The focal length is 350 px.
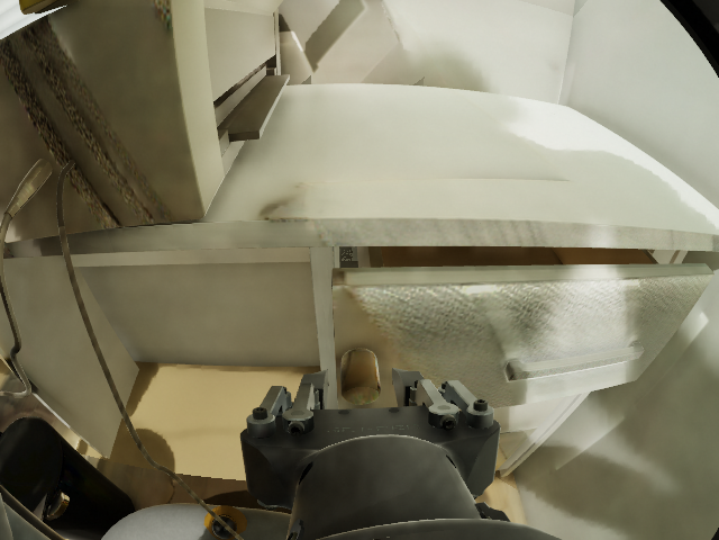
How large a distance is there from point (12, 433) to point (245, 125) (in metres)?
0.759

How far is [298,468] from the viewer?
0.091 meters

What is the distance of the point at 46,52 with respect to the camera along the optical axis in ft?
0.325

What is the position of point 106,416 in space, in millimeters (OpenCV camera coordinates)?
(-683, 395, 726)

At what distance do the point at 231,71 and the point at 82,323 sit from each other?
31.60 inches

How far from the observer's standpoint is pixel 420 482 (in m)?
0.064

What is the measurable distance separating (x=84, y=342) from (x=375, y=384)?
0.850m

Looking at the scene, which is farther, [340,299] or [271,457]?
[340,299]

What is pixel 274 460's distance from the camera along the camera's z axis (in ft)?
0.318

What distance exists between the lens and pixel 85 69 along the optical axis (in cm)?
11.1

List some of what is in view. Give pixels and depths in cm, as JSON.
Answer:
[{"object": "thin curved rod", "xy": [18, 204], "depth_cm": 10.3}]

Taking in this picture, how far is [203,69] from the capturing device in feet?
0.512

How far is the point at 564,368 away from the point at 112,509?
33.96 inches

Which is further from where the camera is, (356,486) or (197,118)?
(197,118)

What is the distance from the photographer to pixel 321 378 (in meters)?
0.184

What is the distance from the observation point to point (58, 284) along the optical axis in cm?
60.0

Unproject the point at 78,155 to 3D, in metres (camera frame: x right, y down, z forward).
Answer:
(-0.147, -0.060, 0.137)
